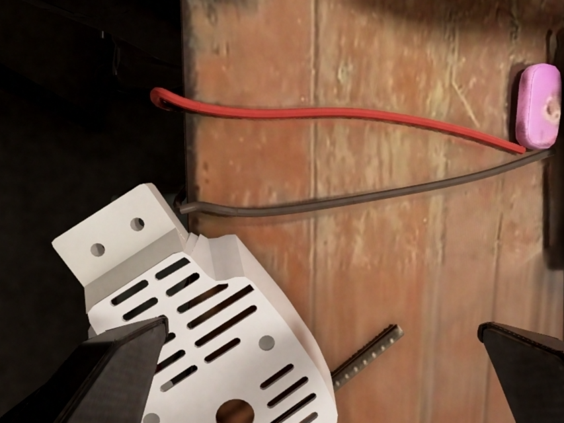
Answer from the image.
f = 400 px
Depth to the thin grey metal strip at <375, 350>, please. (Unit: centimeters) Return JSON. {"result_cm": 17.9}
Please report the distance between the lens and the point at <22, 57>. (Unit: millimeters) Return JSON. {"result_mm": 758}
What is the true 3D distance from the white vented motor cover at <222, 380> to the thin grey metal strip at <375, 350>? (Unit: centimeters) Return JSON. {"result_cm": 7.2}
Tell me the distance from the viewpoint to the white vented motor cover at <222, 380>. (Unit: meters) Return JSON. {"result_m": 0.145}
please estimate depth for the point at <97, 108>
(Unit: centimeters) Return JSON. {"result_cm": 79.2}
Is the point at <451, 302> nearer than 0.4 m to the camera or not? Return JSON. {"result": true}
